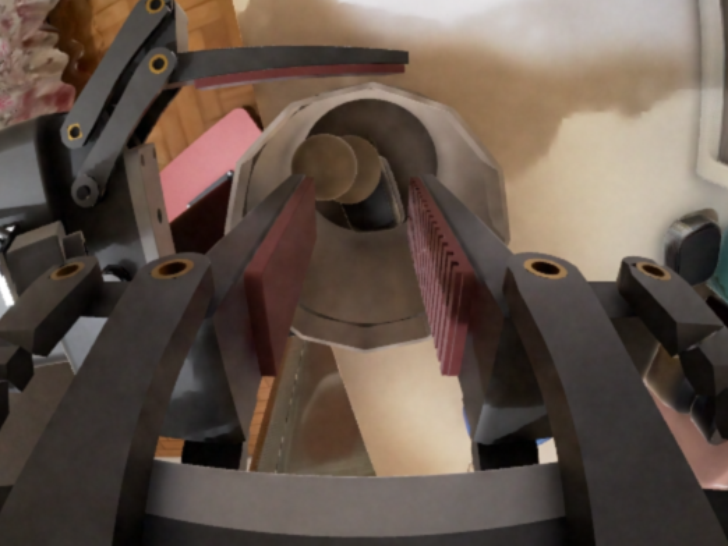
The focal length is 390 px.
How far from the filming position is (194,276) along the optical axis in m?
0.045

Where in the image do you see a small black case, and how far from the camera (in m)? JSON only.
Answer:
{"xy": [696, 238], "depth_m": 0.179}

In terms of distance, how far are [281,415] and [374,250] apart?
2.048 feet

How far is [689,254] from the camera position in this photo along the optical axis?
18.4cm

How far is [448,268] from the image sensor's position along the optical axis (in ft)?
0.214

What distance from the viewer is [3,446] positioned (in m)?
0.258

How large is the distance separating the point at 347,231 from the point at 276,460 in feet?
1.819

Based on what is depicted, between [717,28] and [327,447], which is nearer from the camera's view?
[717,28]

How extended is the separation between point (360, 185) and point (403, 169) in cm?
3.2

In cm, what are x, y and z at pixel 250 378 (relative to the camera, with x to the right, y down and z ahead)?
(-1.9, 1.7, 6.1)

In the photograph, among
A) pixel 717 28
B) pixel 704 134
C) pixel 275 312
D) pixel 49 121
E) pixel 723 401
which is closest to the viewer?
pixel 723 401

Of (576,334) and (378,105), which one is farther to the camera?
(378,105)

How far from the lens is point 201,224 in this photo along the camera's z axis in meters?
0.839

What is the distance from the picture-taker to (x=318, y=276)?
0.145 metres

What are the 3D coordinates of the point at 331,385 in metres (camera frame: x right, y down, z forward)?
(-0.065, 0.219, 0.744)

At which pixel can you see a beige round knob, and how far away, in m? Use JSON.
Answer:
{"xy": [353, 160], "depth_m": 0.142}

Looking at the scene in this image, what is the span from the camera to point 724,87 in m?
0.137

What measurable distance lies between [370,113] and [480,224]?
114 millimetres

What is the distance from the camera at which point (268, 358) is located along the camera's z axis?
0.217 ft
